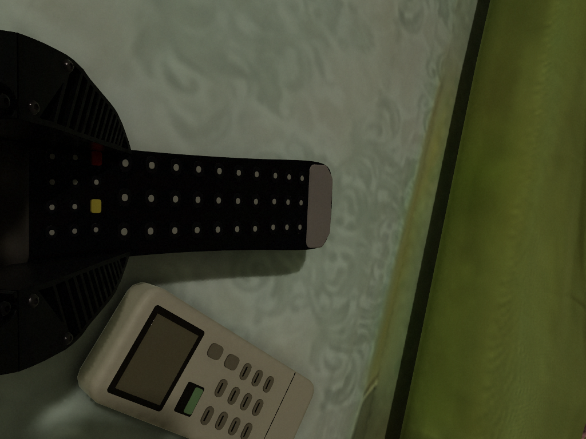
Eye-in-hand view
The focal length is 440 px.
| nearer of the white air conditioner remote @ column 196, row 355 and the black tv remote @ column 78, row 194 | The black tv remote |
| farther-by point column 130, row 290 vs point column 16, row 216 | 63 mm |
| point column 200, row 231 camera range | 199 mm |
